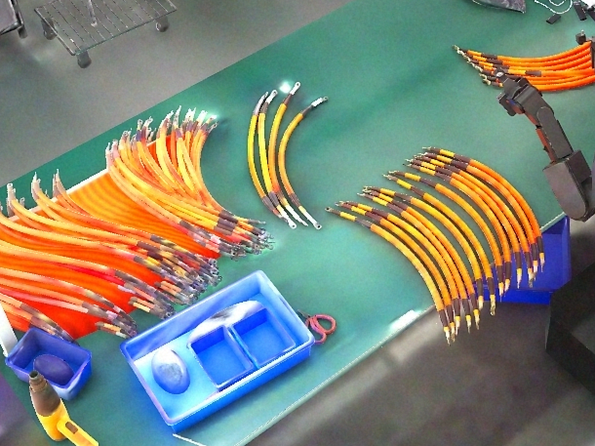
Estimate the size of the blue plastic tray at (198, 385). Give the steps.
True size: about 43.1 cm
Edges: (146, 390), (289, 306)
Size in the image = sqrt((289 - 146)^2 + (390 - 306)^2) = 166 px
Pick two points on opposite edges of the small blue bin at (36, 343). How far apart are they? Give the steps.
True size: about 20.8 cm
Edges: (14, 346), (87, 379)
Size in the image = sqrt((87 - 14)^2 + (379 - 346)^2) = 80 px
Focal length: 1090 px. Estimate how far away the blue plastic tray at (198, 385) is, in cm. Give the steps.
Distance = focal length * true size / size in the image = 1090 * 43.1 / 166 = 283.0 cm
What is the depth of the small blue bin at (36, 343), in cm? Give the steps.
Distance = focal length * true size / size in the image = 1090 * 20.8 / 80 = 283.4 cm
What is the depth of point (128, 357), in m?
2.813
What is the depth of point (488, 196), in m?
3.235
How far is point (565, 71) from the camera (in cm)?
345.3
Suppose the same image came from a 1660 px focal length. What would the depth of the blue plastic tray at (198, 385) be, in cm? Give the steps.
Distance = focal length * true size / size in the image = 1660 * 43.1 / 166 = 431.0 cm
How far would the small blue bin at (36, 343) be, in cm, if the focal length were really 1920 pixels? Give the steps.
Distance = focal length * true size / size in the image = 1920 * 20.8 / 80 = 499.2 cm
